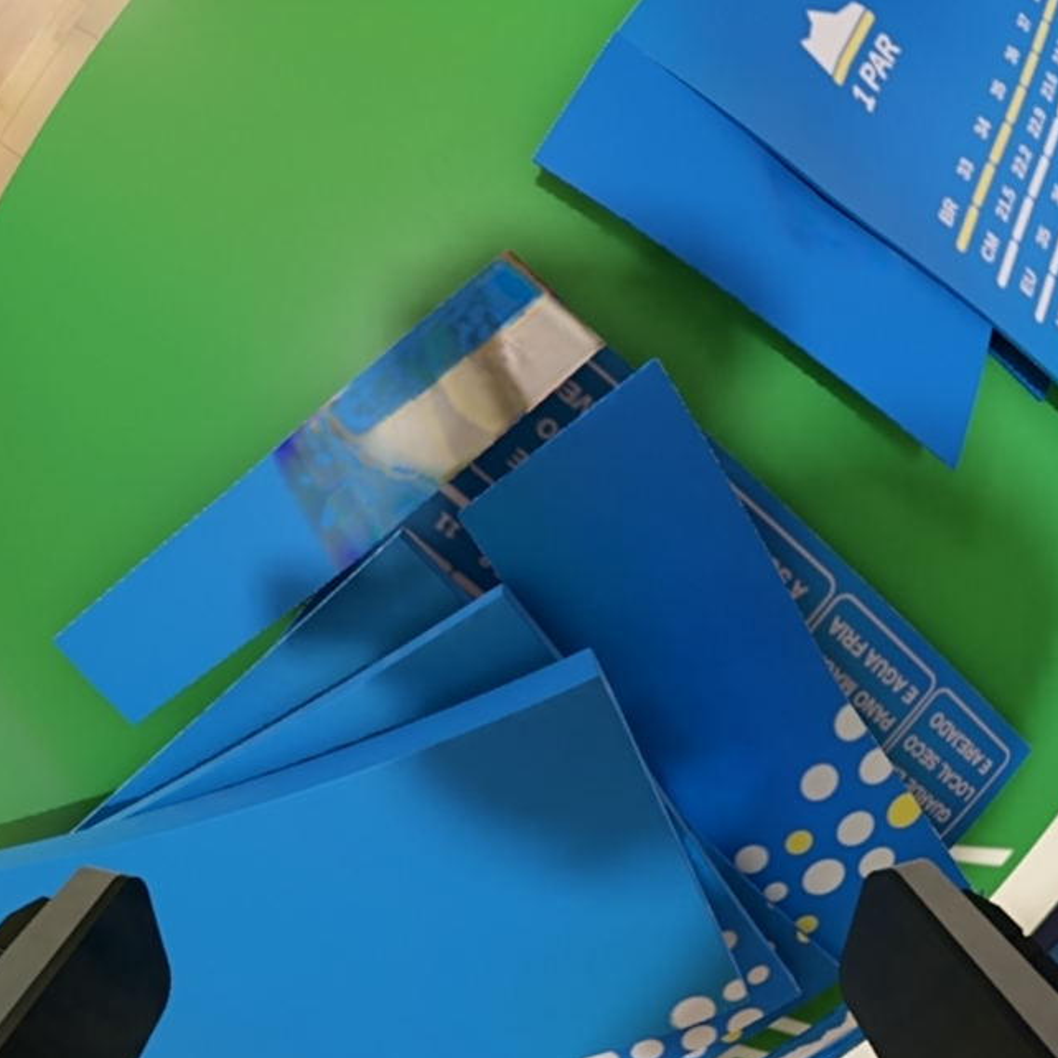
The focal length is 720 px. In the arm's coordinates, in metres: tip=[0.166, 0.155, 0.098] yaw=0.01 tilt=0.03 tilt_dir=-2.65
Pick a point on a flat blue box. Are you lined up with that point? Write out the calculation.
Flat blue box: at (955, 190)
Where the gripper would land: (510, 618)
Gap right in the picture ≈ 0.165 m
Gap up in the picture ≈ 0.141 m
Picture right, in the arm's axes = (cos(yaw), sin(yaw)) = (cos(0.01), sin(0.01)) = (1.000, 0.010)
Picture up, in the arm's axes = (-sin(yaw), cos(yaw)) = (-0.010, 1.000)
Move = gap right × picture right + gap up × picture up = 0.165 × (1.000, 0.010) + 0.141 × (-0.010, 1.000) = (0.164, 0.143) m
Goal = tip + move = (0.166, 0.155) + (0.164, 0.143) = (0.330, 0.298) m
Distance to move = √(0.164² + 0.143²) = 0.218 m
Lined up (within 0.02 m)? 0.218 ≥ 0.02, so no
